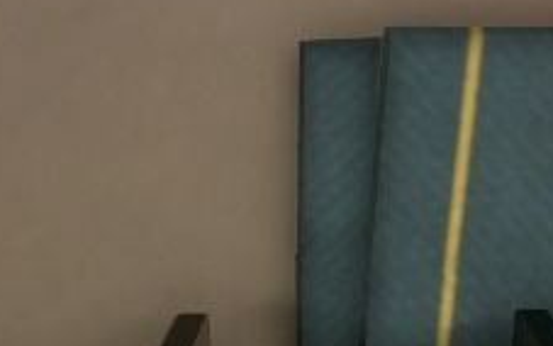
point (364, 215) camera range: 0.17 m
point (486, 317) camera range: 0.17 m
point (281, 103) camera range: 0.17 m
point (517, 305) camera range: 0.17 m
point (534, 198) camera range: 0.16 m
point (339, 67) camera range: 0.16 m
point (305, 159) distance to camera: 0.17 m
d(point (281, 103), point (534, 198)): 0.05 m
